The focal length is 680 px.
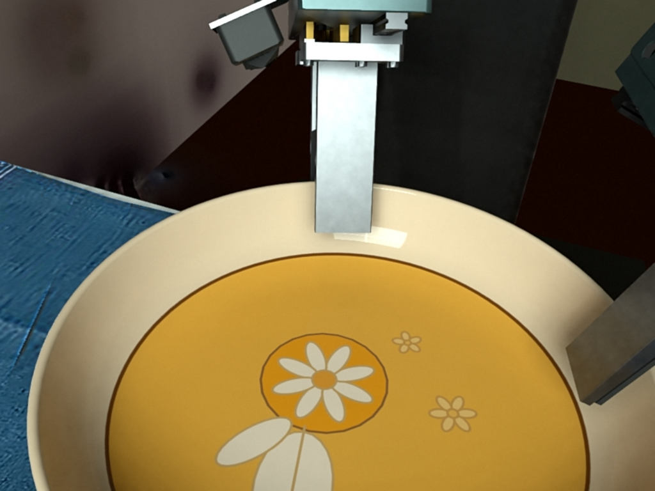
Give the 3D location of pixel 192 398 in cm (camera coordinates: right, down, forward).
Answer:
(-4.9, 5.6, 24.7)

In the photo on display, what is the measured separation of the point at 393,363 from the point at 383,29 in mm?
125

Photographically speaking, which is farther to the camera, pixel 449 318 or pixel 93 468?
pixel 449 318

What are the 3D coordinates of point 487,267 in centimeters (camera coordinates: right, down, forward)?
(6.9, 1.0, 29.4)

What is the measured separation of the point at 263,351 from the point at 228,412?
0.102 feet

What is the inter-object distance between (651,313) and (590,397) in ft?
0.112

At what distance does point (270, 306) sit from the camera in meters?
0.286

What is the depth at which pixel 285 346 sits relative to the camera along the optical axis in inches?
10.60

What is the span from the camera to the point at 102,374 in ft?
0.795

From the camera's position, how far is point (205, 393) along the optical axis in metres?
0.249

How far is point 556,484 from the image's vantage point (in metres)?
0.225

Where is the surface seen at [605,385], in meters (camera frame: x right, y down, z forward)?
(0.088, 0.044, 0.215)

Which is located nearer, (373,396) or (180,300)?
(373,396)

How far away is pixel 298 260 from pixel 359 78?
0.279 feet

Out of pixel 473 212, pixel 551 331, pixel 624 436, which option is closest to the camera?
pixel 624 436

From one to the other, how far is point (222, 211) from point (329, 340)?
7.2 cm

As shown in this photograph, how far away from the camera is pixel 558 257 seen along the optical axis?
271mm

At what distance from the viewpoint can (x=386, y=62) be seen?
265 mm

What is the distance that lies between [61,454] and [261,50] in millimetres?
169

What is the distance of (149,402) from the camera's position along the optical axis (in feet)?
0.799

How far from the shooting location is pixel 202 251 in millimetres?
289

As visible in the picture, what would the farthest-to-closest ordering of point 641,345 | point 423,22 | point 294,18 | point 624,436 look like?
point 423,22, point 294,18, point 624,436, point 641,345

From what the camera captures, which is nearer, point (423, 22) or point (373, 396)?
point (373, 396)
